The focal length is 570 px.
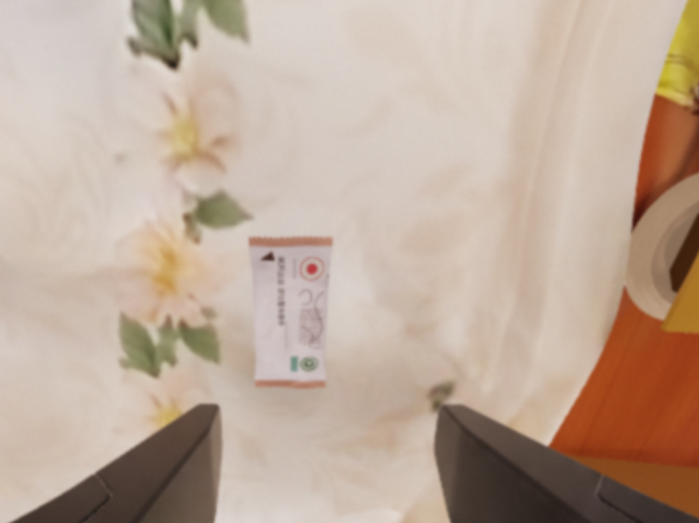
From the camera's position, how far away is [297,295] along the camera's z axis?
0.636 ft

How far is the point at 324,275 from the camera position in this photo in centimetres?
19.6

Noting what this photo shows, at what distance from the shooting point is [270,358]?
0.200 metres

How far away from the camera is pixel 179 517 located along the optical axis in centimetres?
7.0

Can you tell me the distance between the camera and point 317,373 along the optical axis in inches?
8.09

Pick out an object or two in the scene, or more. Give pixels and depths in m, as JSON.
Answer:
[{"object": "small white packet", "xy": [285, 322], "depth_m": 0.196}]
